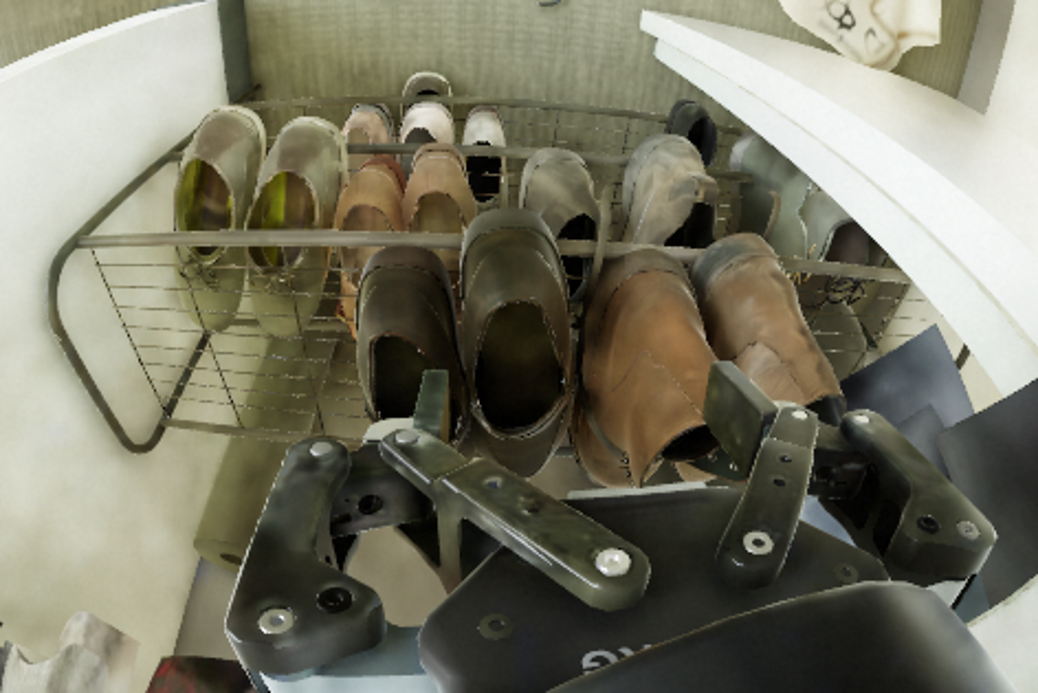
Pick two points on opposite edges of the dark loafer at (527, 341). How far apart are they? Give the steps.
Physical size ≈ 8.5 cm
Edge pixels: (461, 347), (571, 338)
Apparent size = √((571 − 461)² + (347 − 338)²) = 110 px
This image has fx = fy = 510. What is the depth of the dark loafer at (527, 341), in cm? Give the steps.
Depth = focal length × physical size ÷ apparent size = 510 × 8.5 ÷ 110 = 39.4 cm
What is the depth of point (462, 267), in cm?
38.6
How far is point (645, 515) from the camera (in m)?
0.085
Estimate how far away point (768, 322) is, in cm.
32.6
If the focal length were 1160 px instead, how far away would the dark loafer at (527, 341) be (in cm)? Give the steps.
Depth = focal length × physical size ÷ apparent size = 1160 × 8.5 ÷ 110 = 89.6 cm
